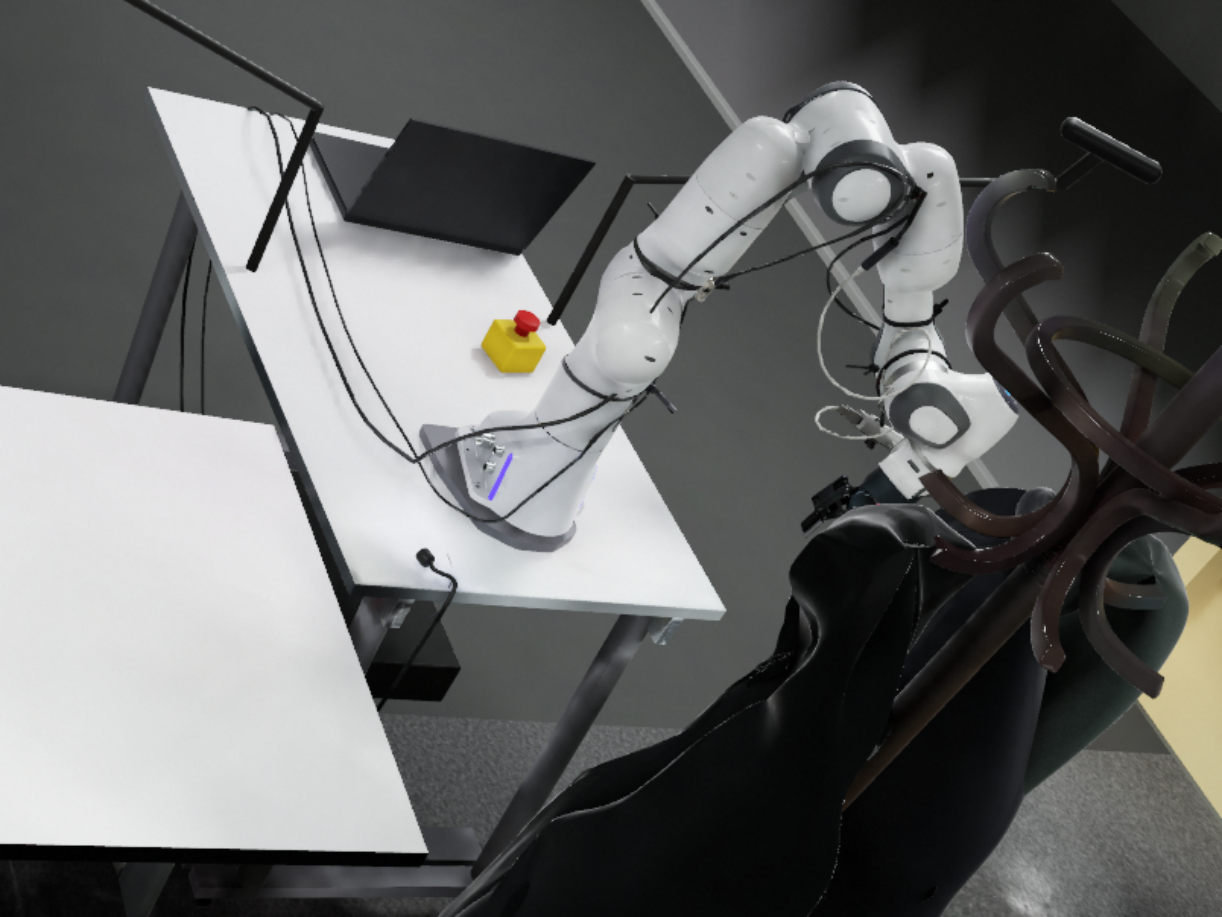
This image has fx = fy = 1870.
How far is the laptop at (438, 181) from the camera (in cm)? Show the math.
True size ≈ 41.7 cm
Edge pixels: (314, 156), (560, 206)
Size in the image = √((560 − 314)² + (206 − 156)²) = 251 px
Depth = focal length × true size ÷ size in the image = 1870 × 41.7 ÷ 251 = 310.7 cm
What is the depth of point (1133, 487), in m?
1.61
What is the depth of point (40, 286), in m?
3.88
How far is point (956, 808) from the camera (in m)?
1.86
